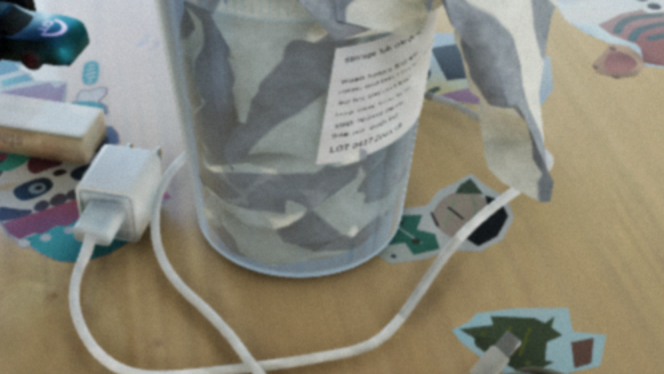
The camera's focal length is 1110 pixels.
The actual distance between the white cable seen at (495, 363) and the white charger seen at (115, 172) is close to 17 cm.
The spot at (470, 281) lies at roughly 42 cm from the camera.
In this image, the depth of the rectangular wooden block seen at (15, 127) is roughly 48 cm.
In camera coordinates, the white cable seen at (495, 363) has a depth of 35 cm.
The white charger seen at (115, 172) lies at roughly 43 cm from the camera.
Looking at the spot at (467, 74) and the spot at (107, 305), the one further back is the spot at (107, 305).
The distance between the lens and the spot at (623, 8) is 59 cm.
The z-distance from the camera to the spot at (182, 358) is 39 cm.
